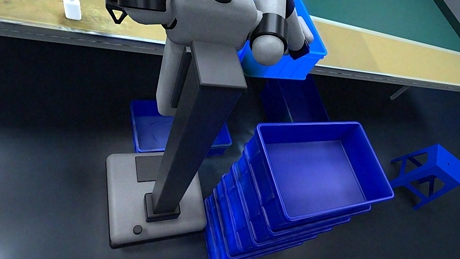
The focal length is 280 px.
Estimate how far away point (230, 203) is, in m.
1.34
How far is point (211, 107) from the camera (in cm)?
66.3
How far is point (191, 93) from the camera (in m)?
0.65
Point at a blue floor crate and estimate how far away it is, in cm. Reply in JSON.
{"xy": [332, 165], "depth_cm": 133.4}
